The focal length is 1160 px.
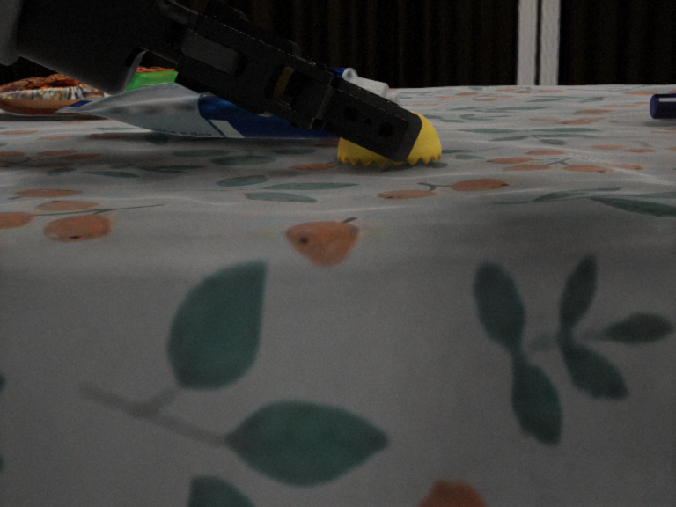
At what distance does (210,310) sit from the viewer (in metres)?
0.35

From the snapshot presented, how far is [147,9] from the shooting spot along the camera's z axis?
47.2 centimetres

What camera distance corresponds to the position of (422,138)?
51.1cm

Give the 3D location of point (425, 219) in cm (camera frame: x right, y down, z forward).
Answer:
(2.8, -1.1, 36.8)

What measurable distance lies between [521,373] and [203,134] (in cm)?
31.4

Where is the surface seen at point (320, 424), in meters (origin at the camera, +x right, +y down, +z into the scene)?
(-0.005, 0.052, 0.352)

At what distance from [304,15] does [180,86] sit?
728 mm

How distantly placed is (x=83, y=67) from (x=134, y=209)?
0.431ft

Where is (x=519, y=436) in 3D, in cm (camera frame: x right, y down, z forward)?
(5.5, 5.5, 35.0)

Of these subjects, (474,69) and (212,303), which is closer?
(212,303)

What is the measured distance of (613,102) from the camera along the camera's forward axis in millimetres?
851

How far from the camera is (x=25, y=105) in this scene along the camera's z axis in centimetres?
76.4

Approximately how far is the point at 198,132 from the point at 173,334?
284mm

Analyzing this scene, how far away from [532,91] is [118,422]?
0.69 metres

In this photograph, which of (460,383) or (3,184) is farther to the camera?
(3,184)

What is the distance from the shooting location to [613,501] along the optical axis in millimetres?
351

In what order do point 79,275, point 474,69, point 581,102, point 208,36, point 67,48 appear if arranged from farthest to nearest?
point 474,69, point 581,102, point 67,48, point 208,36, point 79,275

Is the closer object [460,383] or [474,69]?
[460,383]

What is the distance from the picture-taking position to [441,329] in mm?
352

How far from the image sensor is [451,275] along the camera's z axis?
35.1cm

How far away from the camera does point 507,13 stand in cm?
135.3

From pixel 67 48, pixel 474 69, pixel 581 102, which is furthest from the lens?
pixel 474 69

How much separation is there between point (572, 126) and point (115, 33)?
0.993ft
